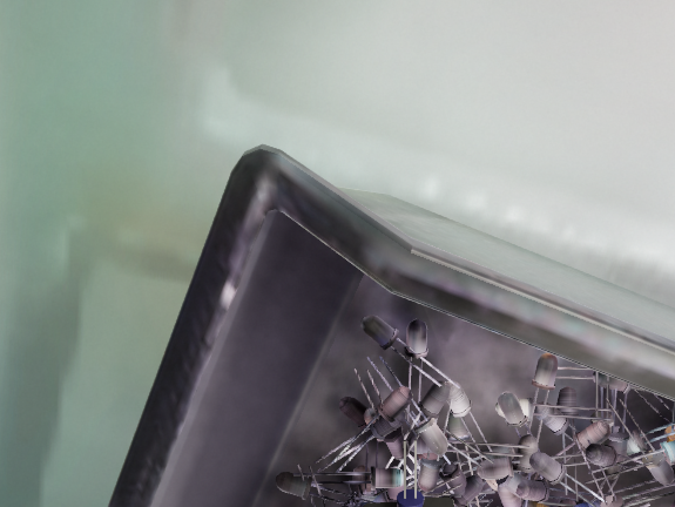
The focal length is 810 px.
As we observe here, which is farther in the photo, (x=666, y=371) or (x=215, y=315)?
(x=215, y=315)

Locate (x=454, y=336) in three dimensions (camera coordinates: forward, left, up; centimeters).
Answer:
(19.6, -2.9, -2.0)

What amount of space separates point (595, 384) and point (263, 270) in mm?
91

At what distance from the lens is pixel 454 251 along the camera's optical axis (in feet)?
0.496

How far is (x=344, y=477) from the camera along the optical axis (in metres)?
0.211

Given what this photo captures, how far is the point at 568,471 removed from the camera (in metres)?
0.209

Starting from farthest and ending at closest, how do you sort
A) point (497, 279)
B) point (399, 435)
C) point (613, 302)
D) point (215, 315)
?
point (399, 435), point (613, 302), point (215, 315), point (497, 279)

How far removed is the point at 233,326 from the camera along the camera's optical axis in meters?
0.148

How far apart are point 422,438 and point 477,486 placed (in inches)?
0.84

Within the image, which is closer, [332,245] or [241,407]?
[332,245]

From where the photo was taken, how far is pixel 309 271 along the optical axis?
0.175 meters

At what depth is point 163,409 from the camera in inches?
5.78

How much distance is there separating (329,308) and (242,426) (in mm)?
34

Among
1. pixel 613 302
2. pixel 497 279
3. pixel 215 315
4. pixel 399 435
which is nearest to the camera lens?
pixel 497 279

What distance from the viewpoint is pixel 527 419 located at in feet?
0.639

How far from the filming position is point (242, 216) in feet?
0.438

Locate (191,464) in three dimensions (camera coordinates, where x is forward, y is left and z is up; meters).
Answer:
(0.172, 0.031, -0.045)

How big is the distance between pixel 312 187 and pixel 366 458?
101 millimetres

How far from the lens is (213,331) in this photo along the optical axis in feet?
0.458

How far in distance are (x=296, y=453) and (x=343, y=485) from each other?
15mm

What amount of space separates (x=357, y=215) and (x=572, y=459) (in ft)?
0.397

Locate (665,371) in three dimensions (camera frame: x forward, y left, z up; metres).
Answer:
(0.118, -0.048, -0.017)
